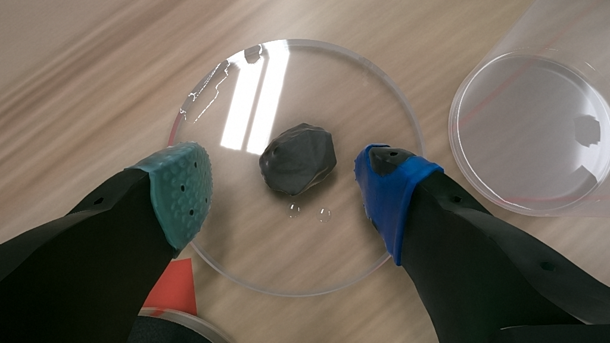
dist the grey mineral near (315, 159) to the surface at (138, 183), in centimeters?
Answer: 5.5
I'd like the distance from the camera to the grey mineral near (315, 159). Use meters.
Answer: 0.123
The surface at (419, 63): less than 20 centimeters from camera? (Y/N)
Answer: Y
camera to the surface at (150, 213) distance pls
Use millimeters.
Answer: 95
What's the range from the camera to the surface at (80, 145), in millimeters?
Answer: 142
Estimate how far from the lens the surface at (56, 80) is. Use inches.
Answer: 5.7
